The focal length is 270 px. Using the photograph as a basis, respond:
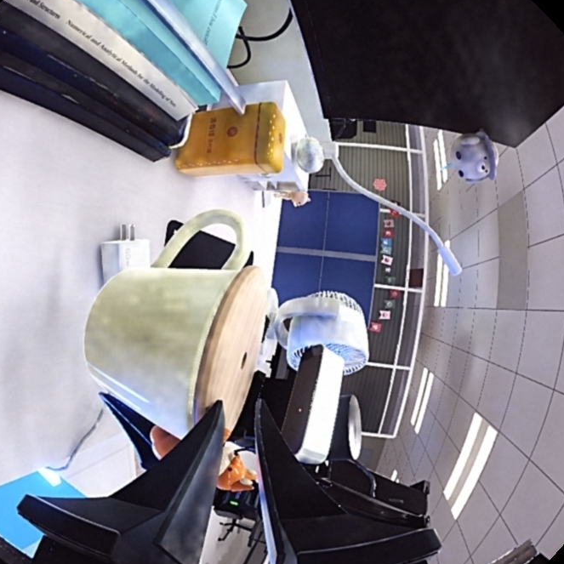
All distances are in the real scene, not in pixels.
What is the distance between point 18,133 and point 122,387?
0.655 ft

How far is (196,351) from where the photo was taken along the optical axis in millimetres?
93

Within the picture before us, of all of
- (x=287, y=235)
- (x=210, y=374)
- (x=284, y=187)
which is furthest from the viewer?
(x=287, y=235)

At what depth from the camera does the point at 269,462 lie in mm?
63

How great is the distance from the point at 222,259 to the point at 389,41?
1.350 feet

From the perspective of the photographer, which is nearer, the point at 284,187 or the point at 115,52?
the point at 115,52

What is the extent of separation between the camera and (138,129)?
0.671 ft

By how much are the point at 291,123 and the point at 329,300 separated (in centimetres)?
36.9

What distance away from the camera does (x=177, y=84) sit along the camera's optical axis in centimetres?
18.5

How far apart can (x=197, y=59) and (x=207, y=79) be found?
2.5 cm

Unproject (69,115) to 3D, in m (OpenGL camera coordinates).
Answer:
(-0.172, 0.141, -0.143)

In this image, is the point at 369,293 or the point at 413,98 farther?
the point at 369,293

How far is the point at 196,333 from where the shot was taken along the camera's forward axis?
0.096 metres

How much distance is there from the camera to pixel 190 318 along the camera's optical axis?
100mm

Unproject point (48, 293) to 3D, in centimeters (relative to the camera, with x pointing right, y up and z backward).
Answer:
(-19.1, -0.8, -16.3)

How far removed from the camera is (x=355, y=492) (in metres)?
0.248

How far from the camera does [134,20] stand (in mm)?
99
